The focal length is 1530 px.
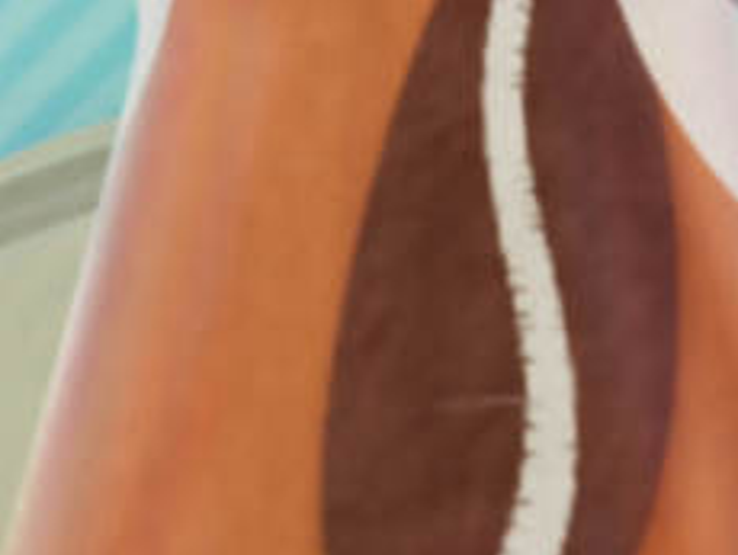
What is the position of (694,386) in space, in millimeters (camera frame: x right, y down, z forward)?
(15, 5, 71)

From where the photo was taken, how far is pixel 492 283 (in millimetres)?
71

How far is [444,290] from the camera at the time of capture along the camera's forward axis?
71mm

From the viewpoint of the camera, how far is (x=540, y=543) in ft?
0.219

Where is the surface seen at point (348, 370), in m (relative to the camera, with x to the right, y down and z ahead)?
(-0.001, 0.004, 0.070)

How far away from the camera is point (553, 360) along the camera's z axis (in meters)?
0.070

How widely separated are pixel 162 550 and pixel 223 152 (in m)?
0.020

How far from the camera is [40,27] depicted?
218mm

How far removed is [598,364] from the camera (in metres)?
0.070

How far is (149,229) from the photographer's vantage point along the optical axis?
7.9cm

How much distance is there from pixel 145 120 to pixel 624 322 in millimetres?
29

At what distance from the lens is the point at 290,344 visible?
7.1cm

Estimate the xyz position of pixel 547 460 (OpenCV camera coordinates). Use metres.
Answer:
(0.008, 0.008, 0.068)

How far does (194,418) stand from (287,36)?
0.77 inches

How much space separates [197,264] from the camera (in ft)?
0.248

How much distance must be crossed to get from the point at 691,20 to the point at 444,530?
0.102 ft
